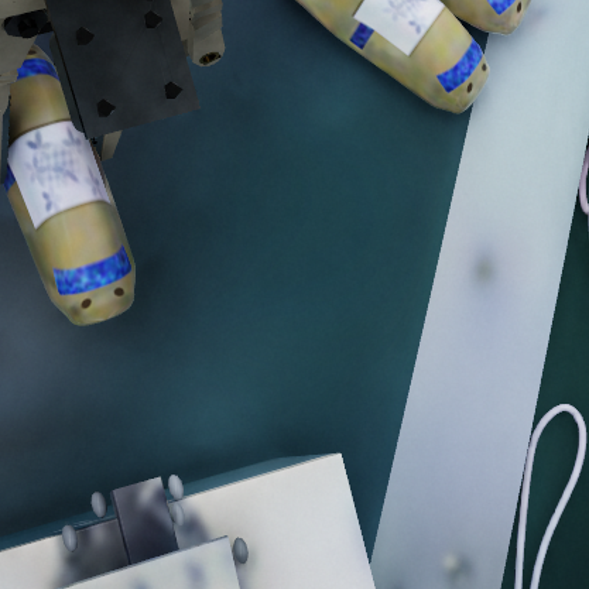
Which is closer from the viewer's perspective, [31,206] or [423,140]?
[31,206]

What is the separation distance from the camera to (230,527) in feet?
1.20

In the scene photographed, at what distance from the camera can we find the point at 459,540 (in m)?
0.45

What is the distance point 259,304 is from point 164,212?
48 millimetres

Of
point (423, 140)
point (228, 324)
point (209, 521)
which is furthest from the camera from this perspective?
point (423, 140)

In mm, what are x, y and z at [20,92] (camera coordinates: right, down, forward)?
(-82, -60, 370)

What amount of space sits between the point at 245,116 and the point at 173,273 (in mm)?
67

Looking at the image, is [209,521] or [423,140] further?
[423,140]

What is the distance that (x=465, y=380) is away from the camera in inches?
18.27

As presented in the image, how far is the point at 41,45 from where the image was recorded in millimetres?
460

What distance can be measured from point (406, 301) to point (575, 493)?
9.9cm

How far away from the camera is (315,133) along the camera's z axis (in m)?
0.47

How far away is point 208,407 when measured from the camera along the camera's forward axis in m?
0.44

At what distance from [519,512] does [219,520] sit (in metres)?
0.15

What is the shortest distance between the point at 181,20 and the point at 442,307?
17.2 centimetres

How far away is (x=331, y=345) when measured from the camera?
0.46 metres

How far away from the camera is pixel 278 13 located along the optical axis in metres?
0.48

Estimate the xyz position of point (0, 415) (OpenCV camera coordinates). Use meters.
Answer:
(-0.102, 0.042, 0.429)

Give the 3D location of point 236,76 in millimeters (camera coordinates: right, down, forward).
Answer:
(-22, -83, 472)

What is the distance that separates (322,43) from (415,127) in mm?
49

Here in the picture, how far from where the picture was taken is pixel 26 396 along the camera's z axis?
43.2 cm

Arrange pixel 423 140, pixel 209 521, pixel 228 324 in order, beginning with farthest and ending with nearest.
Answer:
1. pixel 423 140
2. pixel 228 324
3. pixel 209 521
